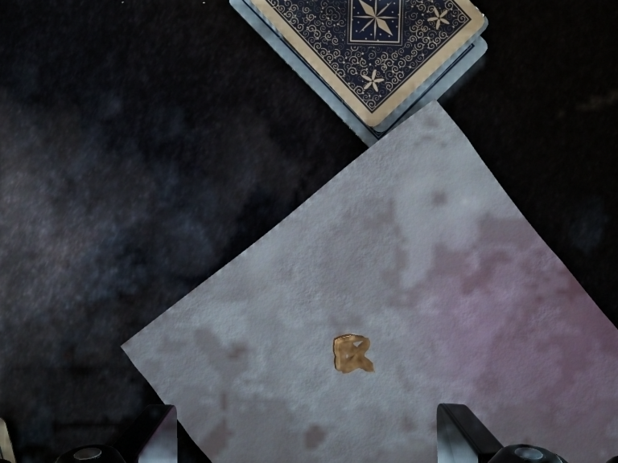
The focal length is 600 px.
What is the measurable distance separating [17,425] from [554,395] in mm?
224

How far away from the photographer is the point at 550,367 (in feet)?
0.811

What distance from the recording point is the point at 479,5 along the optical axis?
0.248 meters

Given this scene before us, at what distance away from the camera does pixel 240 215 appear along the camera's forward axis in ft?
0.822

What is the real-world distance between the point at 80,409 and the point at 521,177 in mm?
208

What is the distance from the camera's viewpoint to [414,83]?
24.1 cm

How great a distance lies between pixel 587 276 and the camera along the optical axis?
9.90 inches

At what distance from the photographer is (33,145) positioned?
249mm

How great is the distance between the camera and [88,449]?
11.7 cm

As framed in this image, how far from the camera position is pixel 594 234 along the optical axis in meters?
0.251

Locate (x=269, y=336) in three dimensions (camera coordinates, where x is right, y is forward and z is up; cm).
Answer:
(-1.6, 24.7, -4.3)

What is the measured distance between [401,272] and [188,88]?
0.116 metres

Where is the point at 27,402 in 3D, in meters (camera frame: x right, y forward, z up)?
(-0.118, 0.253, -0.072)

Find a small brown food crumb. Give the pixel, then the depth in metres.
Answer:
[341, 365], 0.247 metres

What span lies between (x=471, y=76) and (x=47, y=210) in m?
0.184
